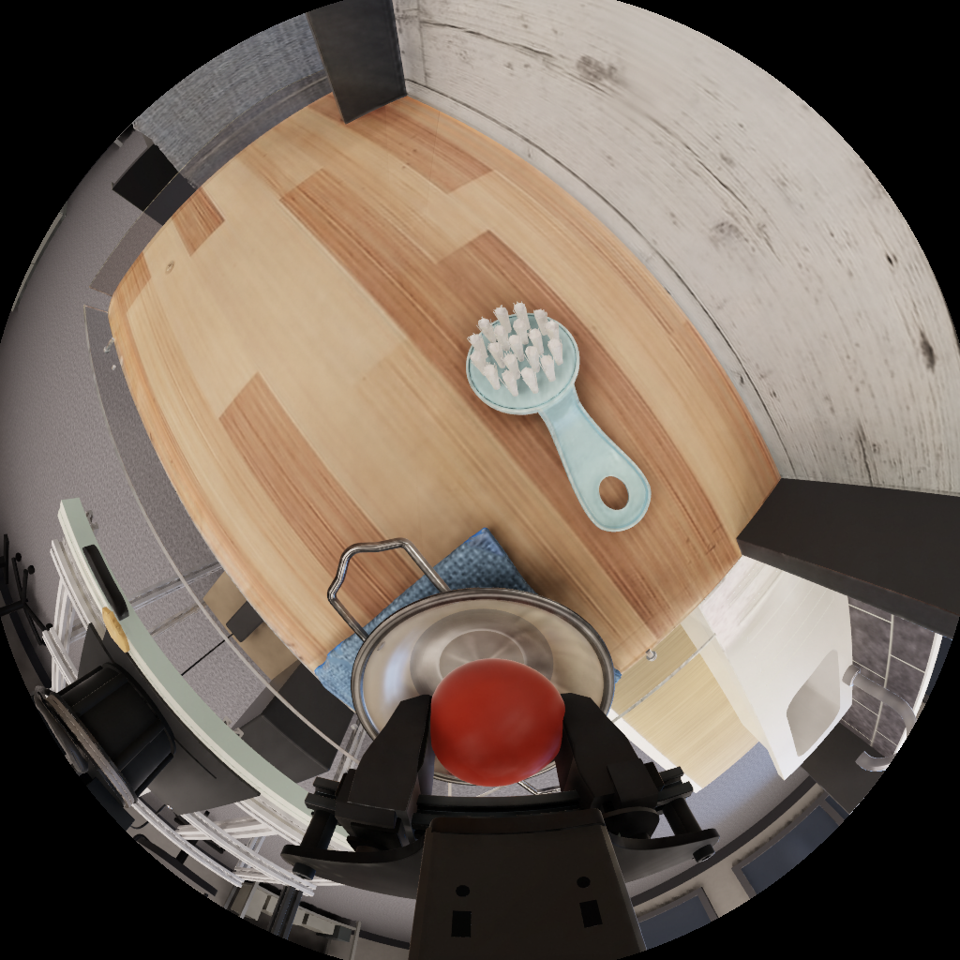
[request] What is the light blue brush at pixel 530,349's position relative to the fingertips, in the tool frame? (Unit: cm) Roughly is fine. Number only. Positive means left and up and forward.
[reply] -1, 12, 1
